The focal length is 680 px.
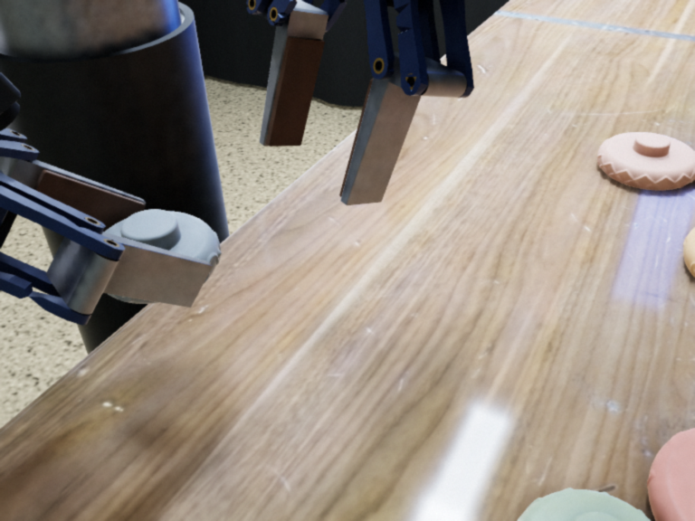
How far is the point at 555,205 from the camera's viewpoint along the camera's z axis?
0.505 meters

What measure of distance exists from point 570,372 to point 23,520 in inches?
11.11

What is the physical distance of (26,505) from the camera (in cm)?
31.4

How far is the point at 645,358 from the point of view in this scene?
37.7cm

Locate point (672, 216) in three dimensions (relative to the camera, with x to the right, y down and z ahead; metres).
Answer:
(0.235, -0.032, 0.489)

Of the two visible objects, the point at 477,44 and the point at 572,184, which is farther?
the point at 477,44

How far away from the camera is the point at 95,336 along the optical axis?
0.614 m

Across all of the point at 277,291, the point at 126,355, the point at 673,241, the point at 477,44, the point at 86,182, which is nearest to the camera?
the point at 86,182

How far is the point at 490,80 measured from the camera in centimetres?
69.9

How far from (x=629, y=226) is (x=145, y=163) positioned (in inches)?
14.06

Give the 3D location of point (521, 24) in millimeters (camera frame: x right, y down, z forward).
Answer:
(215, -291, 835)

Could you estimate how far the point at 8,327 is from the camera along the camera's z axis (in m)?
1.718

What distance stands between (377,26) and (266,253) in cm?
23.4

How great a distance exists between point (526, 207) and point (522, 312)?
0.120 meters

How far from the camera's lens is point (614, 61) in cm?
73.2

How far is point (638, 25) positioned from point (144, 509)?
787 millimetres

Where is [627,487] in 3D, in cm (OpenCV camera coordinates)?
(12.9, 10.5, 31.2)

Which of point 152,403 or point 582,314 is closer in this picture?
point 152,403

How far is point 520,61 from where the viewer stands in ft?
2.419

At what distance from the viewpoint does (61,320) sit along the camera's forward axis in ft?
5.689

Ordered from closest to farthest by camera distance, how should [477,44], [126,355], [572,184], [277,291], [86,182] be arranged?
[86,182] → [126,355] → [277,291] → [572,184] → [477,44]

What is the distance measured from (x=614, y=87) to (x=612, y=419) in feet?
1.438

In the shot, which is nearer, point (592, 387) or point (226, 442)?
point (226, 442)
